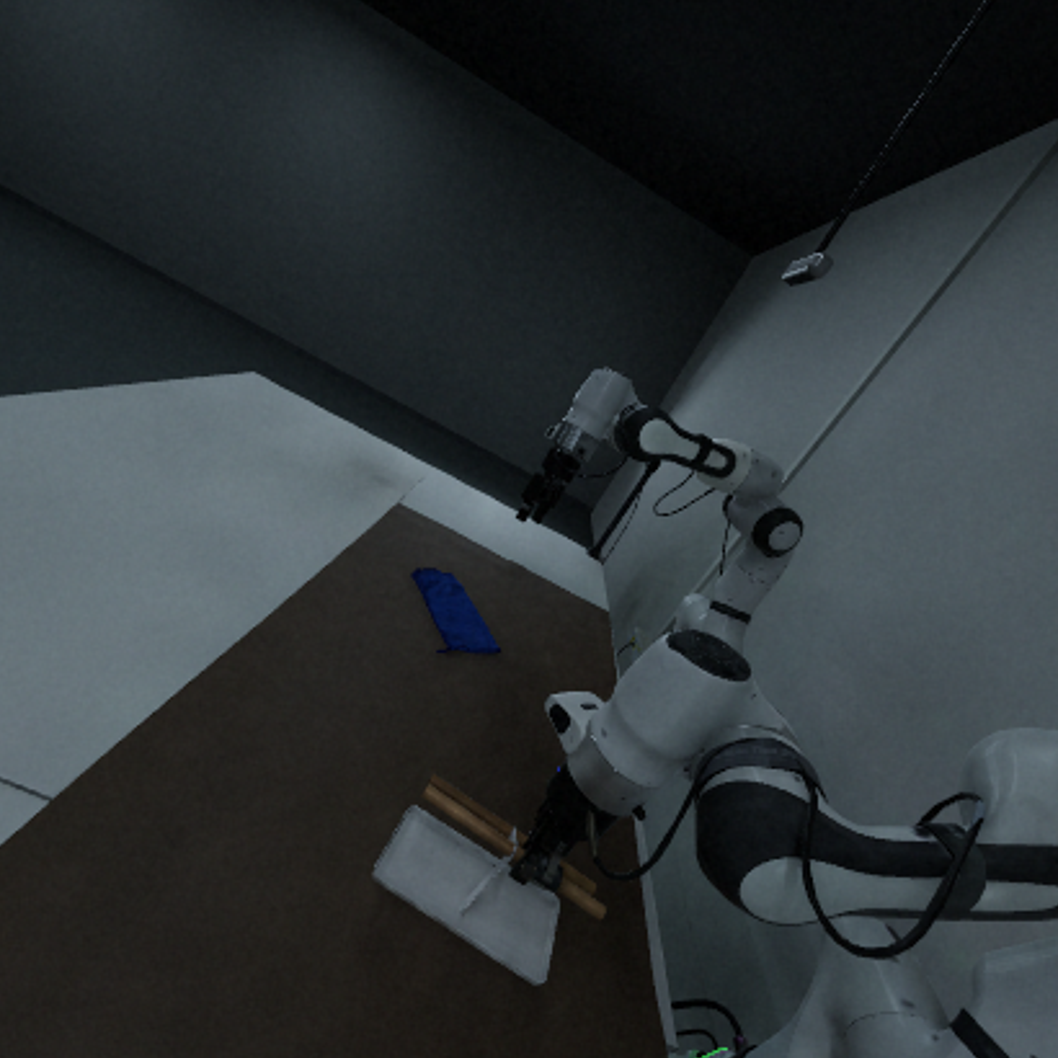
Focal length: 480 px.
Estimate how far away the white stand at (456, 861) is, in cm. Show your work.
True size: about 24.2 cm
Edge pixels: (400, 824), (554, 926)
Size in pixels = sqrt((554 - 400)^2 + (926 - 824)^2) = 185 px
Depth = focal length * true size / size in pixels = 480 * 24.2 / 185 = 62.8 cm
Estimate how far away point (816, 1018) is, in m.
0.566
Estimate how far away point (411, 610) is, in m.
1.134
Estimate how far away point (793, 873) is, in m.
0.316
